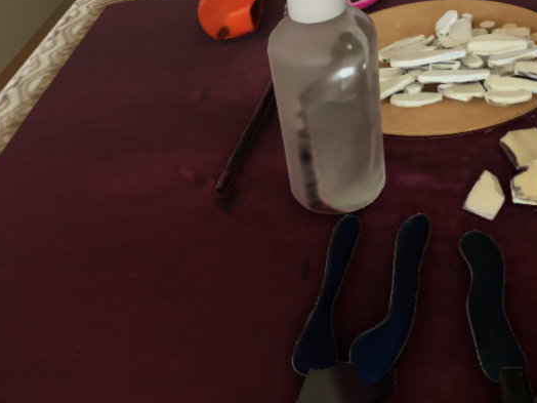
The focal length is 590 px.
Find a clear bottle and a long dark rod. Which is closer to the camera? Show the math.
Clear bottle: at (318, 112), depth ~ 32.1 cm
Long dark rod: at (237, 162), depth ~ 42.6 cm
Comparison: 32.1 < 42.6
Answer: clear bottle
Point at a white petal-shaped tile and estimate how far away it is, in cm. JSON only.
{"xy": [420, 57], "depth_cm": 44.3}
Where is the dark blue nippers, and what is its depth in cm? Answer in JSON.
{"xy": [508, 363], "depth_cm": 26.2}
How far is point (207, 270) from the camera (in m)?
0.366
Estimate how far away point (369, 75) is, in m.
0.315
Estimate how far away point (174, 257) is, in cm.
38.0
